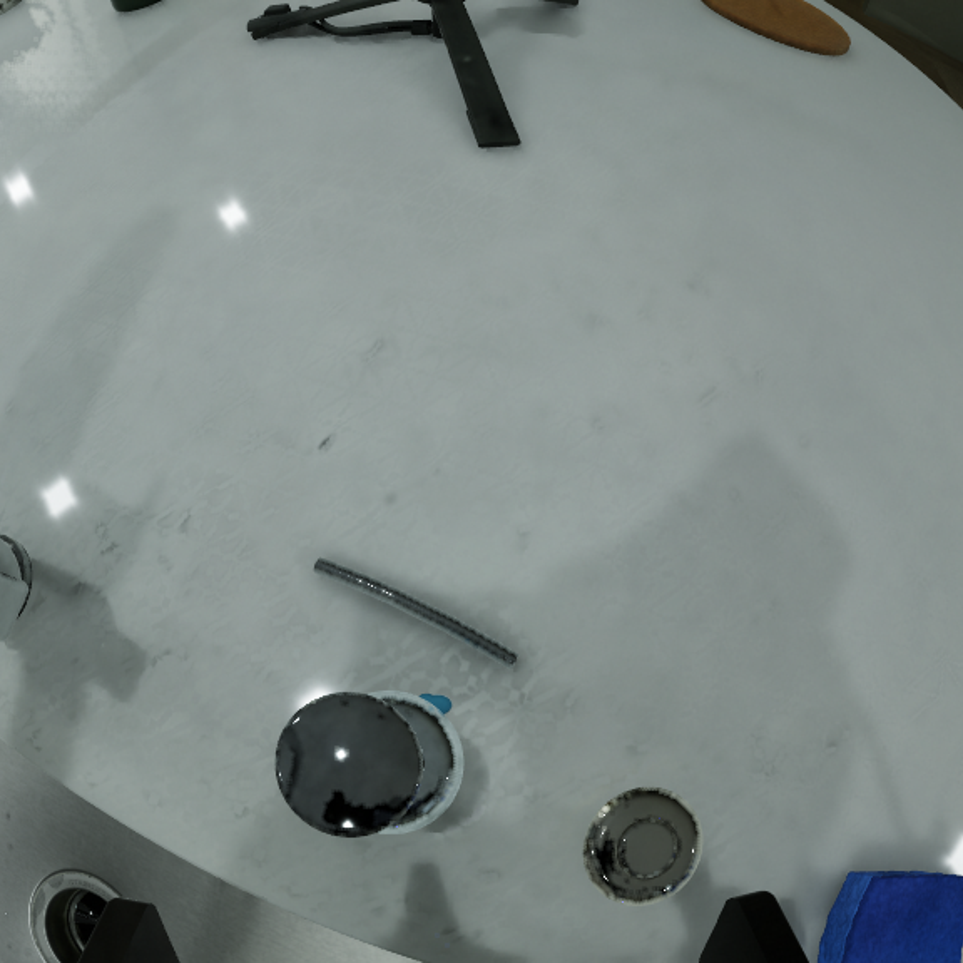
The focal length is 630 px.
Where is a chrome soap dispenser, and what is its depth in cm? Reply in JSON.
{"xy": [338, 763], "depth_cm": 14.1}
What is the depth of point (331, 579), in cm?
24.1
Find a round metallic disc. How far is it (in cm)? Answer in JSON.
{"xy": [654, 846], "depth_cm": 19.1}
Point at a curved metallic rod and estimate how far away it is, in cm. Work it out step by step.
Pixel: (433, 614)
Opposite edges: (317, 561), (516, 659)
Size in the image = sqrt((516 - 317)^2 + (659 - 561)^2) = 222 px
Real size ≈ 8.5 cm
Depth = focal length * real size / size in the image = 630 * 8.5 / 222 = 24.1 cm
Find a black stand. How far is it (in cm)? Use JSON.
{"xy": [468, 47], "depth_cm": 36.9}
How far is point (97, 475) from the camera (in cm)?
26.8
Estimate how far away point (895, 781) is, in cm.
19.6
